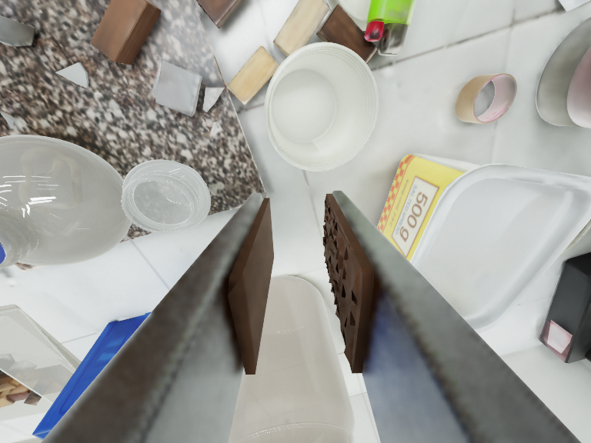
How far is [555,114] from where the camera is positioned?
0.171 metres

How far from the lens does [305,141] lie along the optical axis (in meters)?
0.171

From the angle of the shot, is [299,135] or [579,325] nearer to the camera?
[299,135]

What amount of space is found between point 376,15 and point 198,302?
0.157m

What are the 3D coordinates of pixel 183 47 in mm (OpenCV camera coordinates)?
(-62, -97, 128)

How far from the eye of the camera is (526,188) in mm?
155

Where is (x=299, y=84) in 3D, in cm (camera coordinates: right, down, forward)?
(0.3, -9.1, 15.3)

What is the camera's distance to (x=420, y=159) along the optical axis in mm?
165

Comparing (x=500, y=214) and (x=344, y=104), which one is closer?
(x=344, y=104)

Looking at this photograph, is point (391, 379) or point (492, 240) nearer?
point (391, 379)

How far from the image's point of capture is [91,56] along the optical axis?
12.5 centimetres

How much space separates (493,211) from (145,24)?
253mm

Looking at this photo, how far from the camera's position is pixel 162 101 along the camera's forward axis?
0.128m

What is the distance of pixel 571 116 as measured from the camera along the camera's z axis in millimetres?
163

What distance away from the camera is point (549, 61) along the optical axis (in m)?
0.162

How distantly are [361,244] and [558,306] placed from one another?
16.81 inches

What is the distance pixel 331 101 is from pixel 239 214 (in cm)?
13.4

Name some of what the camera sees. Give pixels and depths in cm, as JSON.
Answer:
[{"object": "off-white plastic container", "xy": [328, 104], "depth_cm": 16.1}, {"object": "clear ridged container", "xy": [158, 195], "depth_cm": 16.0}, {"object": "tape roll", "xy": [502, 94], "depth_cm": 16.5}, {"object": "pale block", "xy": [239, 84], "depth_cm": 13.6}, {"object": "green lighter", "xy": [397, 14], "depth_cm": 11.9}, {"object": "clear rectangular tray", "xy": [25, 318], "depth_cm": 22.2}]
